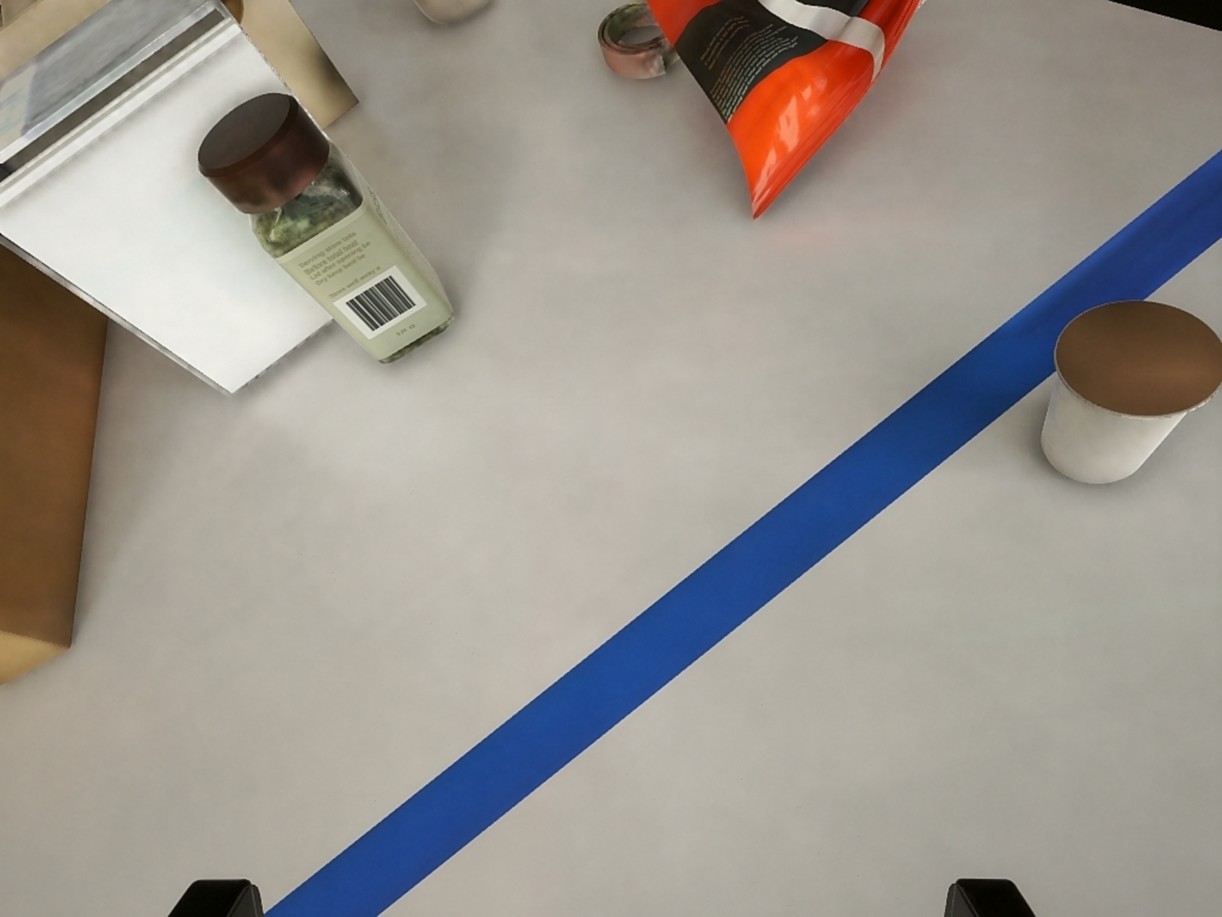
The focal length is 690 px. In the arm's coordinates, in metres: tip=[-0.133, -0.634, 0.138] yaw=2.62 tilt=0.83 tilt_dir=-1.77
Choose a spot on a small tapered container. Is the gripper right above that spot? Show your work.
Small tapered container: pixel (1109, 406)
Spot straight below the gripper: (737, 846)
Error right in the image ~ 0.105 m
Error up in the image ~ 0.093 m
Image right, in the arm's axes = (cos(yaw), sin(yaw)) = (cos(2.62), sin(2.62)) = (-0.867, 0.498)
Image up, in the arm's axes = (-sin(yaw), cos(yaw)) = (-0.498, -0.867)
Move = error right * image right + error up * image up = 0.105 * (-0.867, 0.498) + 0.093 * (-0.498, -0.867) = (-0.137, -0.028) m
New position = tip + move = (-0.133, -0.634) + (-0.137, -0.028) = (-0.270, -0.662) m
Length of the move = sqrt((-0.137)**2 + (-0.028)**2) = 0.140 m
Lined up (within 0.02 m)? 0.140 >= 0.02, so no
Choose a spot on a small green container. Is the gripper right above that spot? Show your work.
Small green container: pixel (351, 237)
Spot straight below the gripper: (737, 846)
Error right in the image ~ -0.123 m
Error up in the image ~ 0.210 m
Image right, in the arm's axes = (cos(yaw), sin(yaw)) = (cos(2.62), sin(2.62)) = (-0.867, 0.498)
Image up, in the arm's axes = (-sin(yaw), cos(yaw)) = (-0.498, -0.867)
Move = error right * image right + error up * image up = -0.123 * (-0.867, 0.498) + 0.210 * (-0.498, -0.867) = (0.002, -0.243) m
New position = tip + move = (-0.133, -0.634) + (0.002, -0.243) = (-0.131, -0.877) m
Length of the move = sqrt(0.002**2 + (-0.243)**2) = 0.243 m
Lined up (within 0.02 m)? 0.243 >= 0.02, so no
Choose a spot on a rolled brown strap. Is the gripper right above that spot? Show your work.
Rolled brown strap: pixel (653, 57)
Spot straight below the gripper: (737, 846)
Error right in the image ~ -0.011 m
Error up in the image ~ 0.354 m
Image right, in the arm's axes = (cos(yaw), sin(yaw)) = (cos(2.62), sin(2.62)) = (-0.867, 0.498)
Image up, in the arm's axes = (-sin(yaw), cos(yaw)) = (-0.498, -0.867)
Move = error right * image right + error up * image up = -0.011 * (-0.867, 0.498) + 0.354 * (-0.498, -0.867) = (-0.167, -0.312) m
New position = tip + move = (-0.133, -0.634) + (-0.167, -0.312) = (-0.300, -0.946) m
Length of the move = sqrt((-0.167)**2 + (-0.312)**2) = 0.354 m
Lined up (within 0.02 m)? 0.354 >= 0.02, so no
